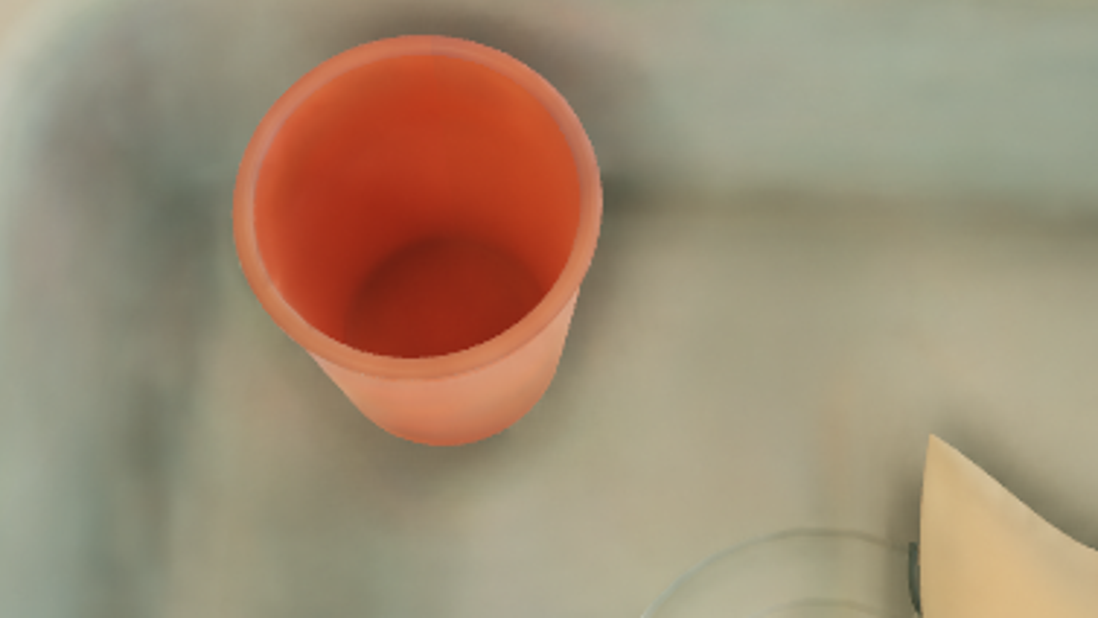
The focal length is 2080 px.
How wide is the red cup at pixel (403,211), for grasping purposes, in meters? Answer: I'd say 0.047 meters.
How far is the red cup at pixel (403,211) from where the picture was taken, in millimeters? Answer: Depth: 281 millimeters.
